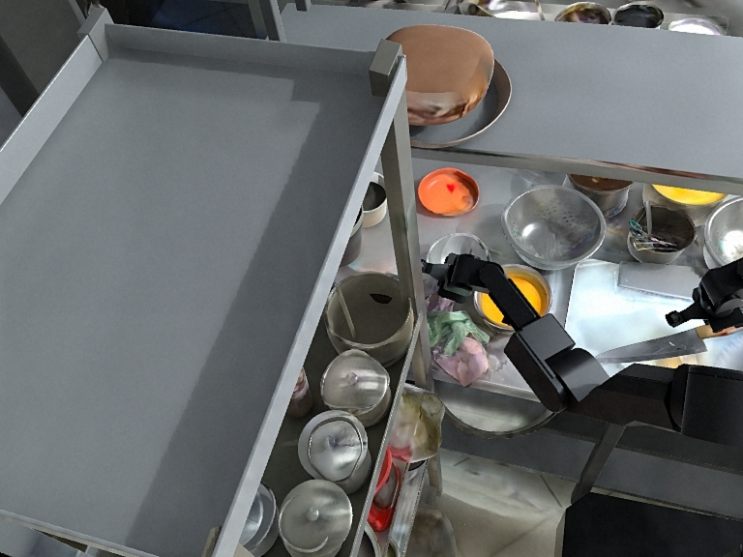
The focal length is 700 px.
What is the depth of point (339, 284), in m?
1.236
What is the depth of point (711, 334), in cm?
150.6
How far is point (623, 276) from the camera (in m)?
1.622
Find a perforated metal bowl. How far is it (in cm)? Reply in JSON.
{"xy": [563, 233], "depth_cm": 174.0}
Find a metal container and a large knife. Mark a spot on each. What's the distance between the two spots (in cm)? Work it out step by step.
Metal container: at (354, 370), depth ~ 115.7 cm
Large knife: at (678, 342), depth ~ 151.1 cm
Offset in the image plane ~ 69.2 cm
Depth offset = 151.1 - 115.7 = 35.4 cm
Total distance = sqrt(offset in the image plane**2 + depth offset**2) = sqrt(69.2**2 + 35.4**2) = 77.7 cm
